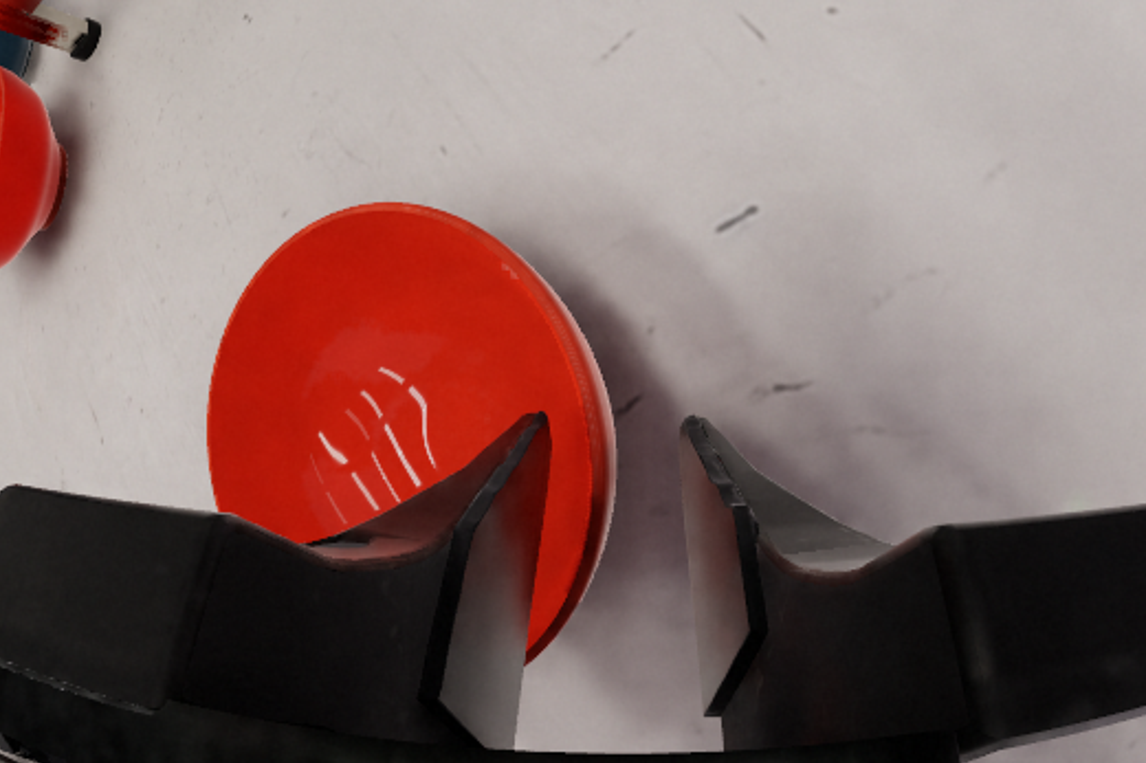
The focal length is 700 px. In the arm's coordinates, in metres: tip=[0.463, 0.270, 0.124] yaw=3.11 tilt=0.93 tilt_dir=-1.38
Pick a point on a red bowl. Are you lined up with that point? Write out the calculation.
Red bowl: pixel (20, 163)
Spot straight below the gripper: (670, 395)
Error right in the image: about -0.296 m
Error up in the image: about 0.102 m
Image right, in the arm's axes = (cos(yaw), sin(yaw)) = (cos(3.11), sin(3.11)) = (-1.000, 0.032)
Image up, in the arm's axes = (-sin(yaw), cos(yaw)) = (-0.032, -1.000)
Move = error right * image right + error up * image up = -0.296 * (-1.000, 0.032) + 0.102 * (-0.032, -1.000) = (0.293, -0.111) m
Target = tip + move = (0.463, 0.270) + (0.293, -0.111) = (0.756, 0.159) m
Length of the move = sqrt(0.293^2 + (-0.111)^2) = 0.313 m
Lined up (within 0.02 m)? 0.313 >= 0.02, so no
